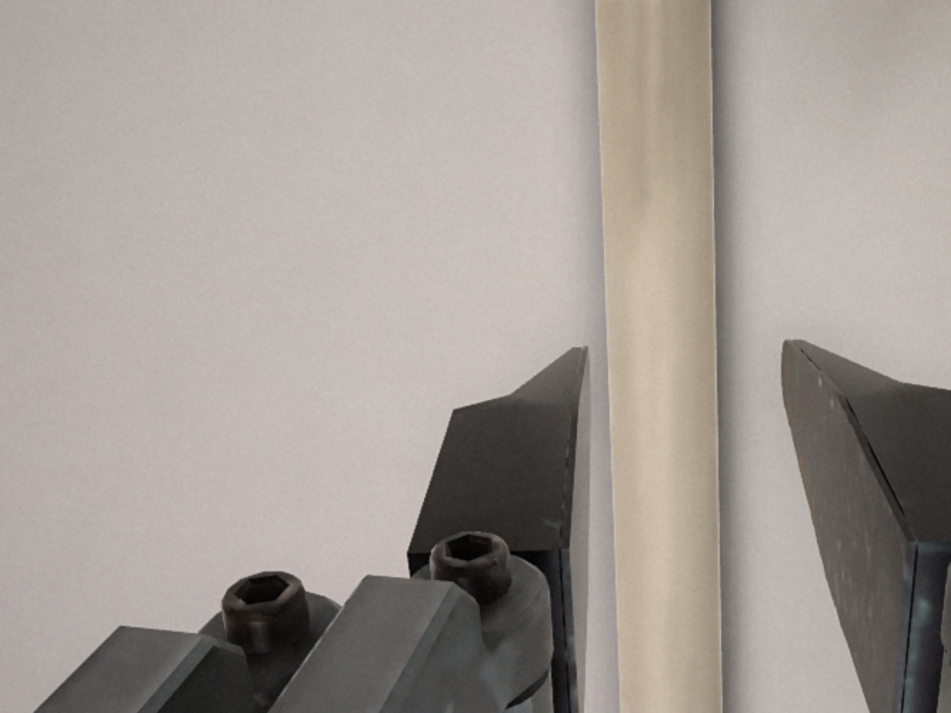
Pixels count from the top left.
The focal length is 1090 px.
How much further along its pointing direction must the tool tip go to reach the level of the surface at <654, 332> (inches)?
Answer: ~0.6 in.
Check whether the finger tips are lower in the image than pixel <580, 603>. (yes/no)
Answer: No.
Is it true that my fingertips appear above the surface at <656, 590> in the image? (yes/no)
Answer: Yes.
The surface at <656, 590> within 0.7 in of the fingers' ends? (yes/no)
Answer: No.
